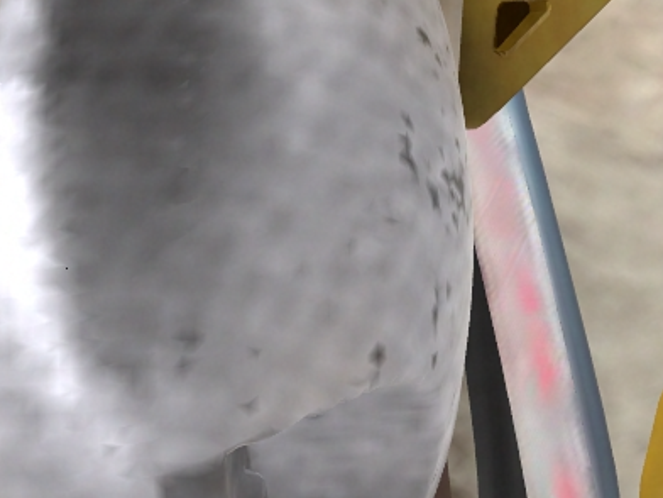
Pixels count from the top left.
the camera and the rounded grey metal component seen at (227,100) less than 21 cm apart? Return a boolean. True
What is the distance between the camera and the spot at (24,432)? 8.3 cm
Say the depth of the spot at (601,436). 20.8 cm
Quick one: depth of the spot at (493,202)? 22.7 cm
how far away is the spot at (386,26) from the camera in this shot 9.9 cm
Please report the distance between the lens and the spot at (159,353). 8.3 cm
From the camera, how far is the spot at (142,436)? 8.3 cm
